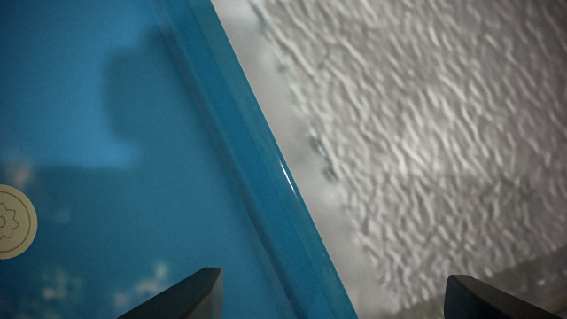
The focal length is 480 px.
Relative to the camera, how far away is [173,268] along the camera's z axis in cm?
17.2

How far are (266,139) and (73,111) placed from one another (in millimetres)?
75

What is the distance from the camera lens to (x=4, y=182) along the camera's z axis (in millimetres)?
171

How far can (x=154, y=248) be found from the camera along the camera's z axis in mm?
172

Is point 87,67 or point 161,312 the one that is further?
point 87,67

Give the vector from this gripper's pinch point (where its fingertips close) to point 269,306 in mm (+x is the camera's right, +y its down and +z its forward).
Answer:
(-16, 23, 65)

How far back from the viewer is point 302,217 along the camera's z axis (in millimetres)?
143

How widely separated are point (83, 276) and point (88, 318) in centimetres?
1.5

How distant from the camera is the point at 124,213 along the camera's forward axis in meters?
0.171

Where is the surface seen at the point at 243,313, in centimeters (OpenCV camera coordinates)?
(-1.5, 5.6, 17.3)

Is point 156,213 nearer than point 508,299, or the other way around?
point 508,299

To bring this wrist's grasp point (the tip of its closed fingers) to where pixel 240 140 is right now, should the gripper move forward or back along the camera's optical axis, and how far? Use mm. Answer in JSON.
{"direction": "forward", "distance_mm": 45}

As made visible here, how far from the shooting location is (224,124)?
0.159 m

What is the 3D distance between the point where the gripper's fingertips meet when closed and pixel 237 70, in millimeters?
70

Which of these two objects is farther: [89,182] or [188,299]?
[89,182]

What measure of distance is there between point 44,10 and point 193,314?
0.445ft

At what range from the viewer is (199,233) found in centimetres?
17.1

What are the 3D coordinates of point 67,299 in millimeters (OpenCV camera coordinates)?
(-78, 51, 174)

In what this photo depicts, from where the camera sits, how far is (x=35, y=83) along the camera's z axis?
16.9 cm

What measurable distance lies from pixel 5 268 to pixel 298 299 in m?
0.107

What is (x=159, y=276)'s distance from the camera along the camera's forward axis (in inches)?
6.79

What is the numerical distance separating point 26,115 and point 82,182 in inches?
1.22

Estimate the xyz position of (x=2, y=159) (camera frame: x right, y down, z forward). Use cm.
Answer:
(-10.1, 0.0, 17.1)

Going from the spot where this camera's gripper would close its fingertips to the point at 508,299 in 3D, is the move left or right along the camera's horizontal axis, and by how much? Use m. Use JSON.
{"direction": "right", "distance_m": 0.030}

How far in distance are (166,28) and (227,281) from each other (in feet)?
0.301
